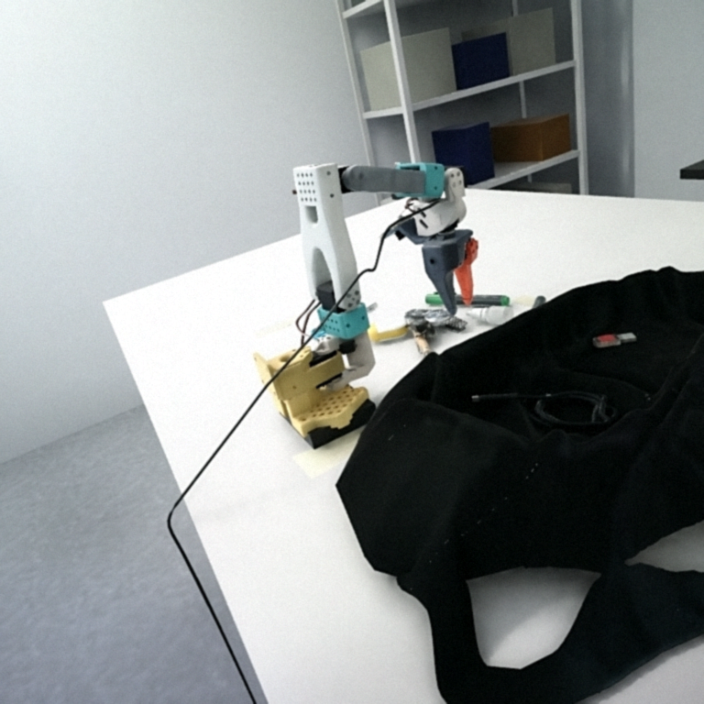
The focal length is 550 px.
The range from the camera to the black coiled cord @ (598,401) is 48.6cm.
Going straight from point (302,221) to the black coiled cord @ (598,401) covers 33.1cm.
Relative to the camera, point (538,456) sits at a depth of 37.9cm.
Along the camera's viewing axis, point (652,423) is 39.3cm out.
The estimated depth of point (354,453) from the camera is 48.2cm.
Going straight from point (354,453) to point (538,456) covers 16.4cm.
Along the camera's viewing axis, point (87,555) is 166.6cm out.
